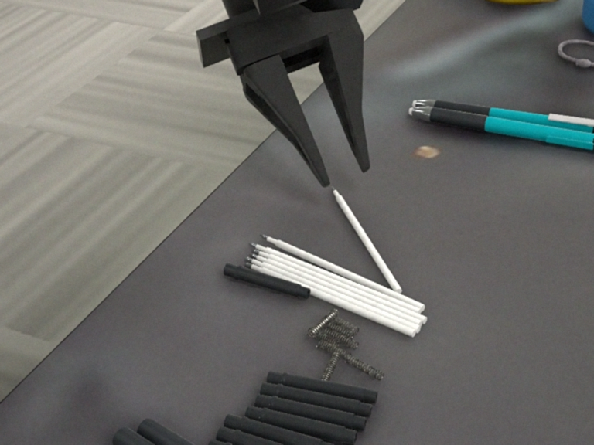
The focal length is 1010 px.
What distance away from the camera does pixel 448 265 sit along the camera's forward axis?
53.7 cm

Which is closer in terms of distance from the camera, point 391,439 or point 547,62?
point 391,439

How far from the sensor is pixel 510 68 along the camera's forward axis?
0.729m

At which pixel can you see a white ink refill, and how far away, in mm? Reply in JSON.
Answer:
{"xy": [353, 221], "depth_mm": 569}

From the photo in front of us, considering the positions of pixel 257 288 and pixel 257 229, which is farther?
pixel 257 229

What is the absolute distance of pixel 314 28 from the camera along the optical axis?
547 mm

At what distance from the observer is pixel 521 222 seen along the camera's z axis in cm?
56.8

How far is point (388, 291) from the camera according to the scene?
515 mm

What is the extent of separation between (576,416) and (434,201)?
18.1 centimetres

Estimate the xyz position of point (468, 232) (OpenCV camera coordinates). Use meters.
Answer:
(0.095, 0.006, 0.561)

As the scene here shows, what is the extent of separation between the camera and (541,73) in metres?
0.720

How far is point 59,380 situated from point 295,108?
19.0 cm

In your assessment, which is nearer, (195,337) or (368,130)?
(195,337)

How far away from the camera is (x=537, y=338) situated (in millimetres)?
486

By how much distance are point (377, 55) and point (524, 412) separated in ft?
1.238

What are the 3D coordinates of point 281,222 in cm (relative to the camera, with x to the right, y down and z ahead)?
(-0.9, 0.0, 57.8)

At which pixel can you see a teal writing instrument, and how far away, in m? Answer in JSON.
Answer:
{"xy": [584, 139], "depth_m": 0.624}

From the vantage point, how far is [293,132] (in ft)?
1.817

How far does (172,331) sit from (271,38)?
0.167 meters
